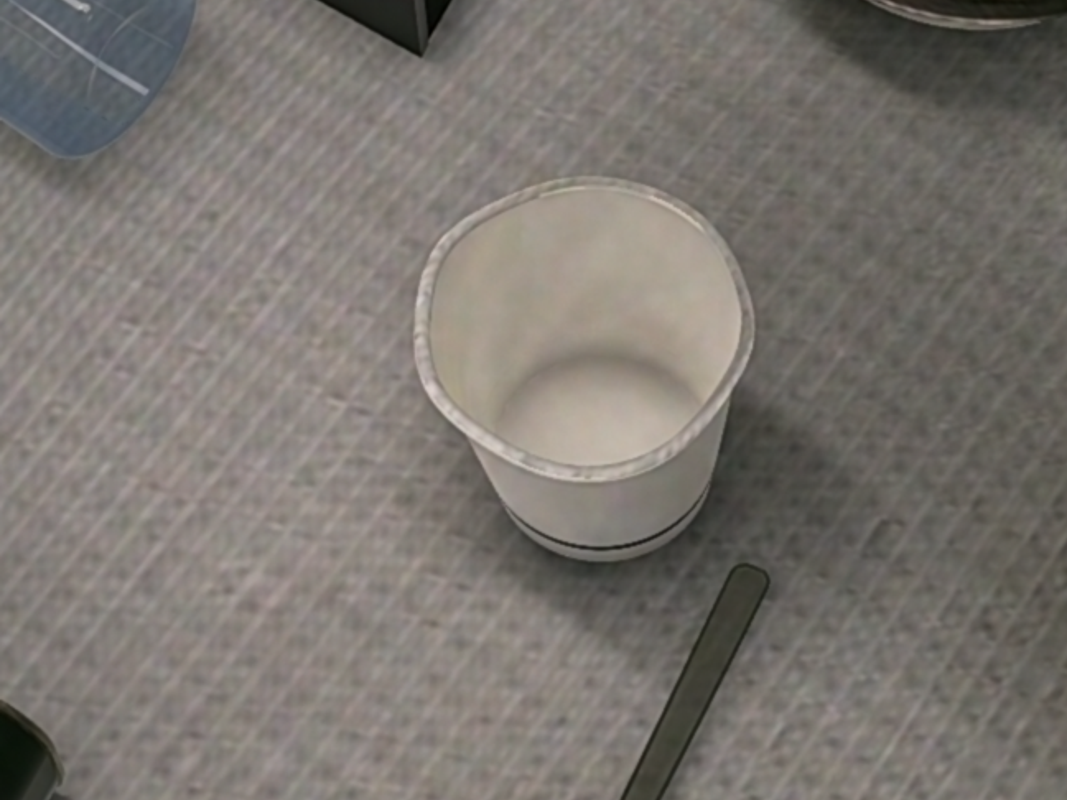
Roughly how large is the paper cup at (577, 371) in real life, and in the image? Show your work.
Actual size ≈ 7.3 cm
Edge pixels: (471, 444), (737, 263)
Apparent size = sqrt((737 - 471)^2 + (444 - 263)^2) = 322 px
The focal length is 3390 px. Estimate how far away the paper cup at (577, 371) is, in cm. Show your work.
Depth = focal length * actual size / apparent size = 3390 * 7.3 / 322 = 76.9 cm
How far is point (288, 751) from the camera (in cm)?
78.2
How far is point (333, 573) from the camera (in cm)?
80.4
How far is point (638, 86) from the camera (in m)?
0.87
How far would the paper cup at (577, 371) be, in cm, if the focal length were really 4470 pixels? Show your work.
Depth = focal length * actual size / apparent size = 4470 * 7.3 / 322 = 101.3 cm
